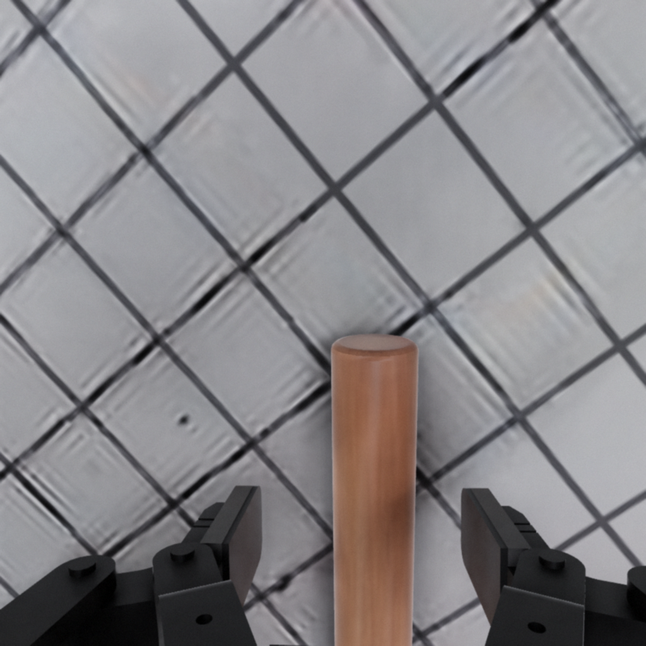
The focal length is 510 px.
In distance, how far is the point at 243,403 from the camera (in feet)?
0.57

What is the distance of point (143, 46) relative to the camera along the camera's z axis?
0.15 metres

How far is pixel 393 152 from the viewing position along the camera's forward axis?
0.505ft

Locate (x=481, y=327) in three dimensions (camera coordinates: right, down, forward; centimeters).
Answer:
(5.0, 0.1, 16.2)

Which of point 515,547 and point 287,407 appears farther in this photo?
point 287,407

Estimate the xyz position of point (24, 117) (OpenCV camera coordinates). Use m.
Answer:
(-0.094, -0.065, 0.160)

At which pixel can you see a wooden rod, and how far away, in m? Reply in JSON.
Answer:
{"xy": [366, 559], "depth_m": 0.152}

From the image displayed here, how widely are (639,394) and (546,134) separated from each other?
0.09 metres

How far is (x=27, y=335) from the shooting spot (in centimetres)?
17.4

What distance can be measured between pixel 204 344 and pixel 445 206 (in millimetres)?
90

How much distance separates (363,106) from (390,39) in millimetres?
20

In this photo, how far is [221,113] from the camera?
155mm

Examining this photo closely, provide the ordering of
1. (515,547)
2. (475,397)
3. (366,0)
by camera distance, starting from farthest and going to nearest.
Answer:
(475,397) > (366,0) > (515,547)

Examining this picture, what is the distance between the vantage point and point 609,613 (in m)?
0.09

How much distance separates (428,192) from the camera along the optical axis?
155 millimetres

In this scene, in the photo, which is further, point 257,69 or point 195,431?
point 195,431

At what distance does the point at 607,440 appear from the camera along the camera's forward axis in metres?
0.17

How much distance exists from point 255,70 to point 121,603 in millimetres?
142
